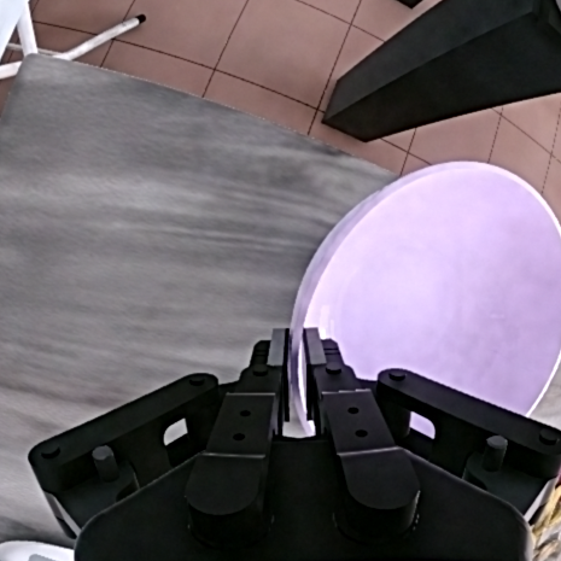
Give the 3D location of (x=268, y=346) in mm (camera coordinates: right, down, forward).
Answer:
(-5, 25, 145)

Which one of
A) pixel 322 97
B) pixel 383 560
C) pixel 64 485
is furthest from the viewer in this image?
pixel 322 97

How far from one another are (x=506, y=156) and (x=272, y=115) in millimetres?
813

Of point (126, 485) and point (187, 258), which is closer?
point (126, 485)

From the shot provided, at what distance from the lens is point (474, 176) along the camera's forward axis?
0.478 ft

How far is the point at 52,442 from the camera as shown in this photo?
73 mm

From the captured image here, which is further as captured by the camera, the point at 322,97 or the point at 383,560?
the point at 322,97

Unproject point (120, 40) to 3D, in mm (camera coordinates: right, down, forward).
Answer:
(-438, -639, 834)

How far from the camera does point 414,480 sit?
5.5 centimetres

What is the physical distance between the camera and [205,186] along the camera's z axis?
0.25 metres

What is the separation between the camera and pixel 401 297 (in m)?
0.21

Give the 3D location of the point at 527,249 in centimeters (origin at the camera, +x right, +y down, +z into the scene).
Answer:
(12.9, -1.6, 17.3)

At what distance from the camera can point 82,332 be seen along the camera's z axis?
0.25 m

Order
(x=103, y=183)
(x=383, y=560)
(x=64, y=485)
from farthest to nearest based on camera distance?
1. (x=103, y=183)
2. (x=64, y=485)
3. (x=383, y=560)

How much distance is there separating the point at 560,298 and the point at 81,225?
292 mm

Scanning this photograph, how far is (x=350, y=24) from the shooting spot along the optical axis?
0.94m

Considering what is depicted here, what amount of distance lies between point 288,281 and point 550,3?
15.13 inches

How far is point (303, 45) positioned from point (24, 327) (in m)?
1.00

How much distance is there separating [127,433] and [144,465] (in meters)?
0.01

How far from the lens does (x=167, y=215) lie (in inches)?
9.63

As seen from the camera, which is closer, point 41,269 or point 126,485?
point 126,485

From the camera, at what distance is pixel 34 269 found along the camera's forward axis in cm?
23.3

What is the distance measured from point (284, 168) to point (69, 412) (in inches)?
9.61
